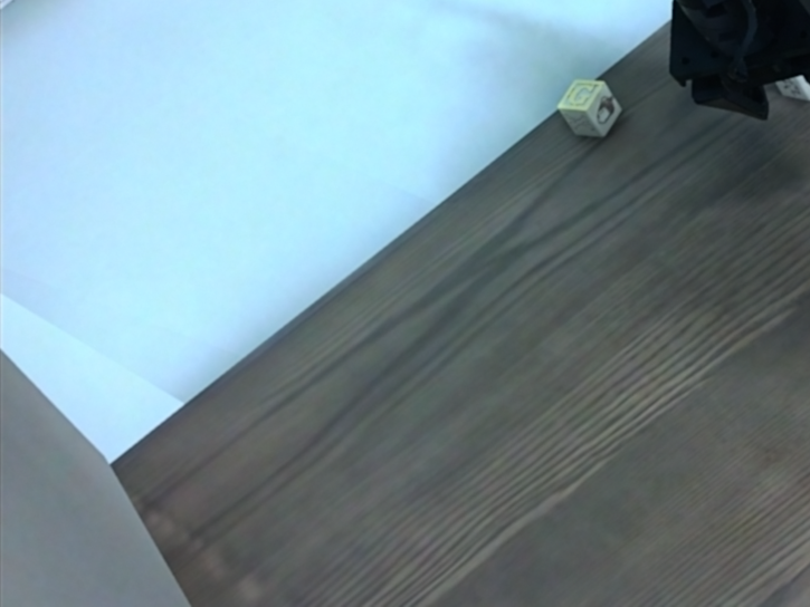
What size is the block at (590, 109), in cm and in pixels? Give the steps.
Physical span: about 4.7 cm
Edge pixels: (573, 83), (606, 133)
Apparent span = sqrt((606 - 573)^2 + (133 - 83)^2) = 60 px
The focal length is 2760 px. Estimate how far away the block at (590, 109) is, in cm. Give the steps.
Depth = focal length * physical span / apparent span = 2760 * 4.7 / 60 = 216.2 cm
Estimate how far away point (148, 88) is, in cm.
197.2
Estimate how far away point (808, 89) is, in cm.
199.4
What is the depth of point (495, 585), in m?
1.810
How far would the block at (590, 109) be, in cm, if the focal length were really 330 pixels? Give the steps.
Depth = focal length * physical span / apparent span = 330 * 4.7 / 60 = 25.9 cm
